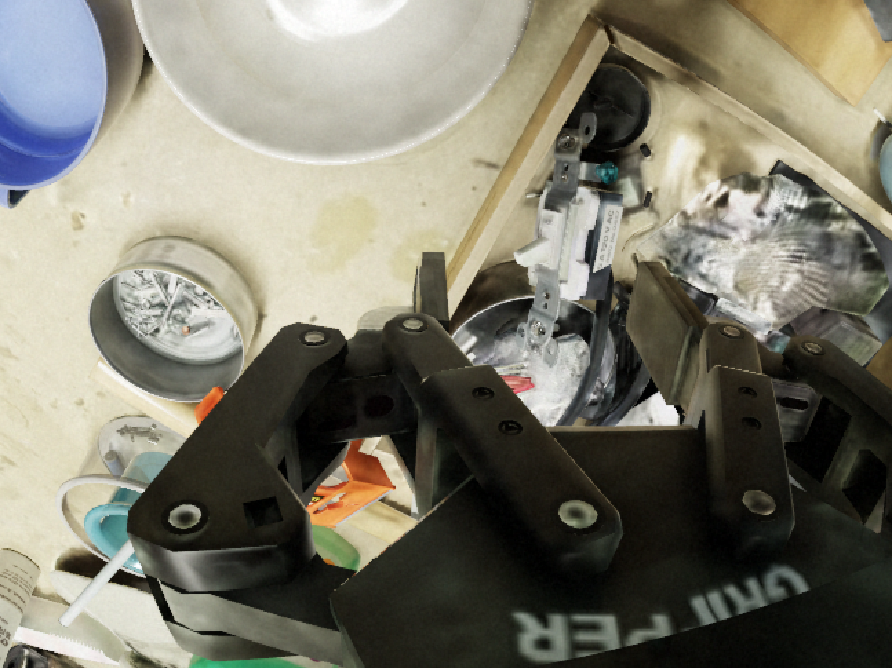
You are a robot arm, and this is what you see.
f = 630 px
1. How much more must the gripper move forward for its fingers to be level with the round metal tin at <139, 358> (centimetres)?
12.6 centimetres.
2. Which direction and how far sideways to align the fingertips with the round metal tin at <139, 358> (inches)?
Just about 7.5 inches left.
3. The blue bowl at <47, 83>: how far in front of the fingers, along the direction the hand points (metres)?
0.117 metres ahead.
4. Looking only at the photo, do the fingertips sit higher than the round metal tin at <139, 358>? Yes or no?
Yes.
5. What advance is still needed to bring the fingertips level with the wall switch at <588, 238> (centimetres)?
8.1 centimetres.
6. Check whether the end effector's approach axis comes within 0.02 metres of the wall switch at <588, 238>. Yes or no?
no
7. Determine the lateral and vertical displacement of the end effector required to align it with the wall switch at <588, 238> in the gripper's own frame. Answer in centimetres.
The gripper should go 3.6 centimetres right and 1.9 centimetres down.
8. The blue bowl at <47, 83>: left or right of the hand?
Pretty sure it's left.
